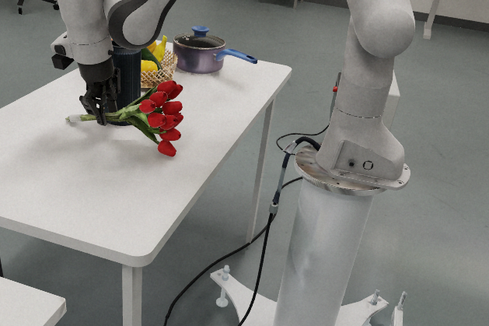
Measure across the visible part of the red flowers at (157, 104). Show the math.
Real size ~ 14.0 cm
Endpoints: (141, 131), (172, 80)
Size in pixels = sqrt((172 - 141)**2 + (131 - 80)**2) = 60 px
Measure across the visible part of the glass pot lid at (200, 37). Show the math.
Real size ~ 15.4 cm
Endpoints: (173, 37), (219, 37)
Size in pixels = 219 - 173 = 46 px
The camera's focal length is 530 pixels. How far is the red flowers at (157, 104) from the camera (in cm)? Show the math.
Depth = focal length * real size / size in pixels = 530 * 14.0 / 60 = 123.7 cm
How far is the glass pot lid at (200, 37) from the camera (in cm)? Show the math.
Depth = focal length * real size / size in pixels = 530 * 15.4 / 46 = 177.4 cm
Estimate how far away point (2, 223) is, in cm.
99.6
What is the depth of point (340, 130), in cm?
120.1
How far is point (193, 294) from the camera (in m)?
1.97
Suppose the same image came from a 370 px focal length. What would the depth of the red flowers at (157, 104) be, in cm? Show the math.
Depth = focal length * real size / size in pixels = 370 * 14.0 / 60 = 86.3 cm
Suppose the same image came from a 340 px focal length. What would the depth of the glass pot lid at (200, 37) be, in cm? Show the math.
Depth = focal length * real size / size in pixels = 340 * 15.4 / 46 = 113.8 cm
